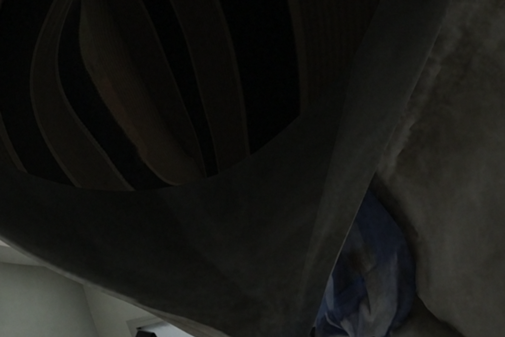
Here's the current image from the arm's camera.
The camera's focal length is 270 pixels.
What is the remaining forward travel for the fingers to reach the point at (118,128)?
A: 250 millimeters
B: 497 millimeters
A
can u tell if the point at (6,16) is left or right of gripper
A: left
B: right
A
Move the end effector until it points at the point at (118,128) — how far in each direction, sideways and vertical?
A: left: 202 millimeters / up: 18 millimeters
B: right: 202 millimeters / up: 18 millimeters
A
